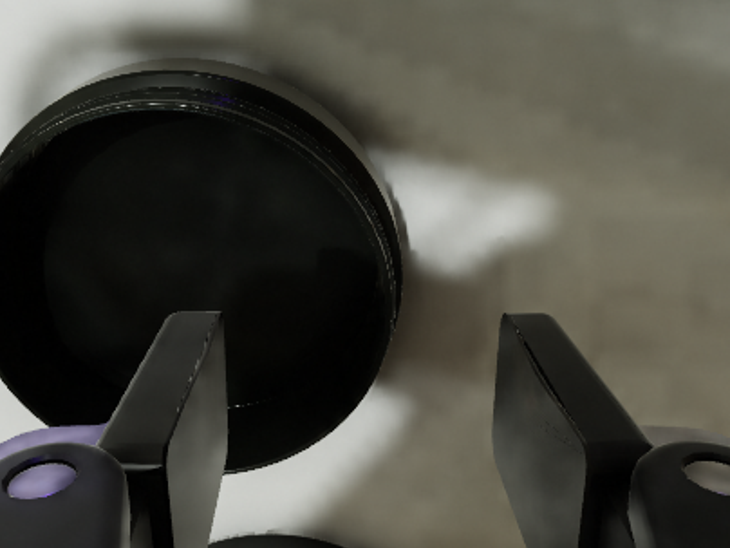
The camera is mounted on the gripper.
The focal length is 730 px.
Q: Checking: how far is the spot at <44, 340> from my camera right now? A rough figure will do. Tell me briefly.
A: 18cm or so.
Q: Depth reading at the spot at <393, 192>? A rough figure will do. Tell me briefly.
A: Close to 17cm.
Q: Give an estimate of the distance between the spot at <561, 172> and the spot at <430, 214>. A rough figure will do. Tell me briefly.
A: 3cm
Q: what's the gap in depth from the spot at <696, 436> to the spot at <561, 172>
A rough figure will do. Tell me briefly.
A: About 10cm further away.
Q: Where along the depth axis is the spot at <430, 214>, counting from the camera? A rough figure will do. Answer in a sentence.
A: I'd estimate 18cm.
